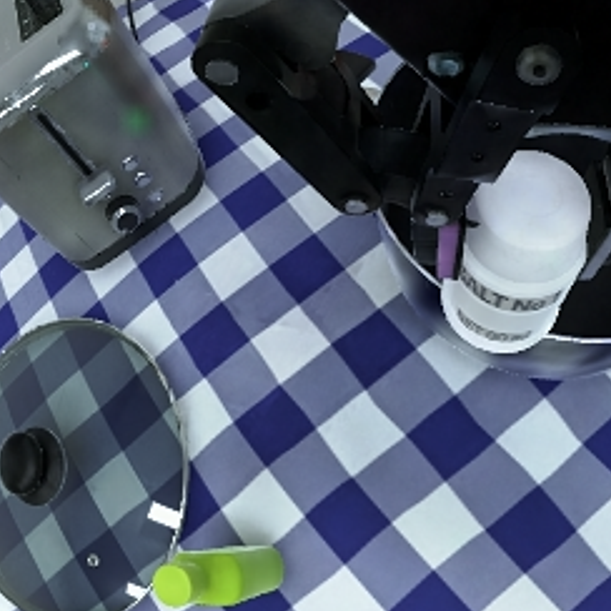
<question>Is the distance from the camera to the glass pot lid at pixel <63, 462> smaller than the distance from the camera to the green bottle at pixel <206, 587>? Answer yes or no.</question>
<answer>No.</answer>
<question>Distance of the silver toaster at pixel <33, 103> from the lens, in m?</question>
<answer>0.298 m.</answer>
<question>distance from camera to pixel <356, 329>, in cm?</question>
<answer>36.9 cm.</answer>
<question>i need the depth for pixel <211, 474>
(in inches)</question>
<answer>14.0 in.</answer>
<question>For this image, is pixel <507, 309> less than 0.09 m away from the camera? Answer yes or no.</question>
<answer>No.</answer>
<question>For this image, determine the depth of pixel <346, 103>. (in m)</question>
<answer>0.103 m.</answer>
